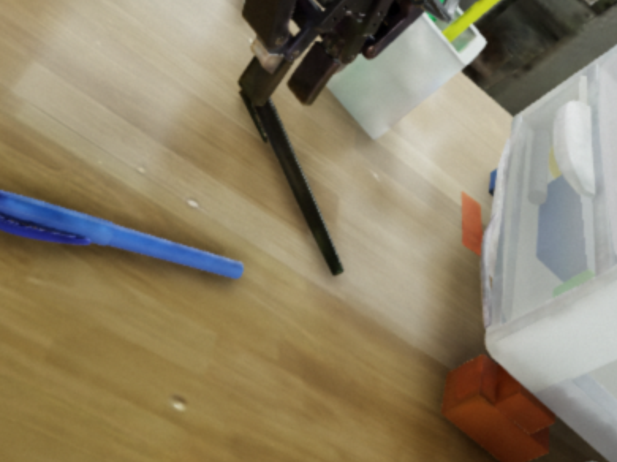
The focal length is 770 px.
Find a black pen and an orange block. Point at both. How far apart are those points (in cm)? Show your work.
Black pen: at (320, 236), depth: about 46.2 cm
Orange block: at (472, 385), depth: about 45.5 cm
Gap in the image plane: about 12.6 cm
Depth gap = 46.2 - 45.5 = 0.7 cm
Total distance = sqrt(gap in the image plane^2 + depth gap^2) = sqrt(12.6^2 + 0.7^2) = 12.6 cm
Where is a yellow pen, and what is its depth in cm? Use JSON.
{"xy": [451, 34], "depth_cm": 53.6}
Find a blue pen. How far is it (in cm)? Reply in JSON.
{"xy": [166, 253], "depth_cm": 37.1}
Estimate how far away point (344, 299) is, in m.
0.457
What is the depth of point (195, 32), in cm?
49.7
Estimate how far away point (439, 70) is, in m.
0.533
